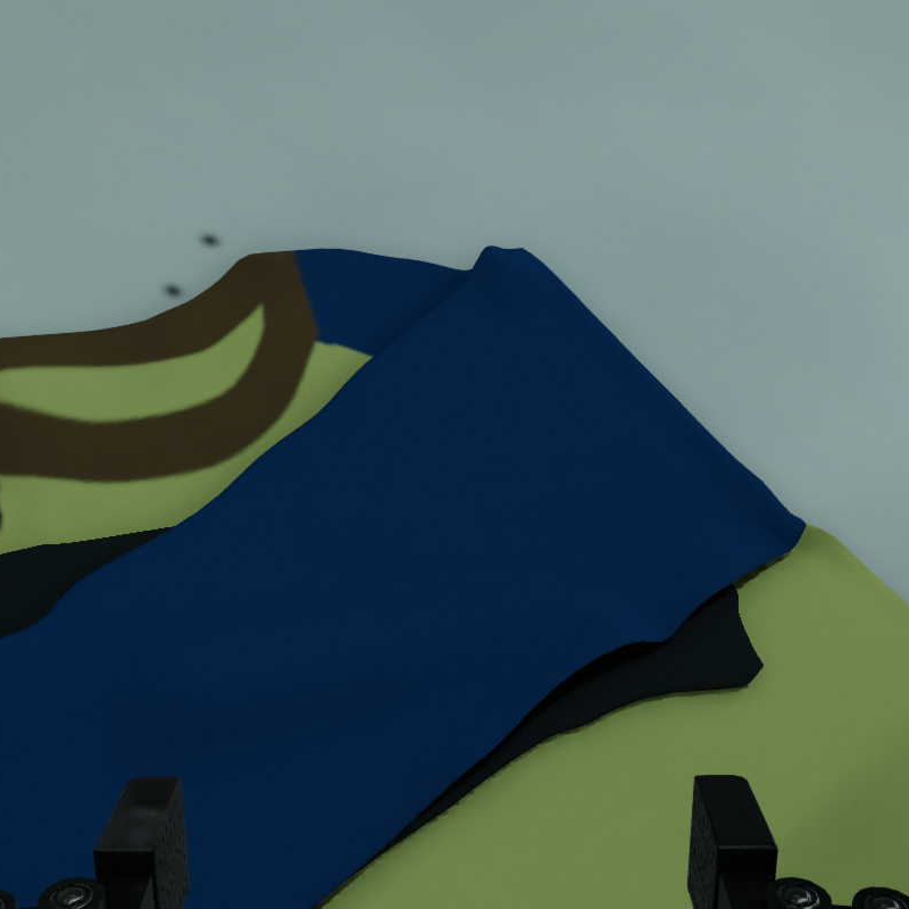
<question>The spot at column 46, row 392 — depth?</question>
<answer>0.388 m.</answer>
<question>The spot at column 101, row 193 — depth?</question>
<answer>0.460 m.</answer>
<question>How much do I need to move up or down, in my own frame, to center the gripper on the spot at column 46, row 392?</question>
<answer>0.003 m up.</answer>
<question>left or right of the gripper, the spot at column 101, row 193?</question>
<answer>Left.</answer>
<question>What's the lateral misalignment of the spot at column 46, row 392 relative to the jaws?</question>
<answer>0.120 m left.</answer>
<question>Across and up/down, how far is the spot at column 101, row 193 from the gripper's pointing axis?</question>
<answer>0.123 m left, 0.050 m up.</answer>
